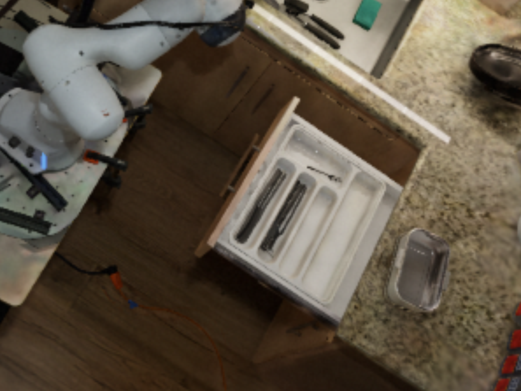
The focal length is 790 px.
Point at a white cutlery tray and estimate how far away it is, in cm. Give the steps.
Location: (304, 256)
Edges: (258, 183), (359, 243)
Size in pixels = √((359 − 258)² + (243 − 183)²) = 117 px
Physical size ≈ 30.2 cm
Distance from the camera = focal length × physical size ÷ size in pixels = 790 × 30.2 ÷ 117 = 203.9 cm
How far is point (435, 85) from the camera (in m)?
2.195
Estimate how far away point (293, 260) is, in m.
1.975
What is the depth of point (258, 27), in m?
2.073
